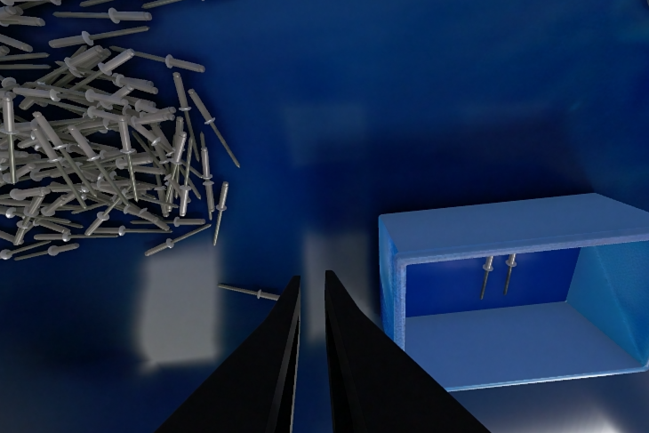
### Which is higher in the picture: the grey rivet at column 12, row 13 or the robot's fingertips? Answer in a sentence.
In the picture, the grey rivet at column 12, row 13 appears higher than the robot's fingertips.

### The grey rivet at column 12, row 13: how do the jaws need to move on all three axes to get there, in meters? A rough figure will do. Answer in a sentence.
Move 0.13m to the left, 0.10m up and 0.06m forward.

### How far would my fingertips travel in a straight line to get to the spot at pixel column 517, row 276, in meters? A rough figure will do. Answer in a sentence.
Distance is 0.16m.

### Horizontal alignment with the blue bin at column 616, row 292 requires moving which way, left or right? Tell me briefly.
My answer: right.

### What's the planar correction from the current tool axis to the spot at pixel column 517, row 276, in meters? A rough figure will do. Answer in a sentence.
To line the gripper up with the spot at pixel column 517, row 276 in its own frame, it should move 0.14m to the right and 0.05m down.

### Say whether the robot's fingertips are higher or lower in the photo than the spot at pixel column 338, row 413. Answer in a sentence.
In the photo, the robot's fingertips appear higher than the spot at pixel column 338, row 413.

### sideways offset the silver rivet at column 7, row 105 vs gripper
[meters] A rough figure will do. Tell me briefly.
Should be 0.14m to the left.

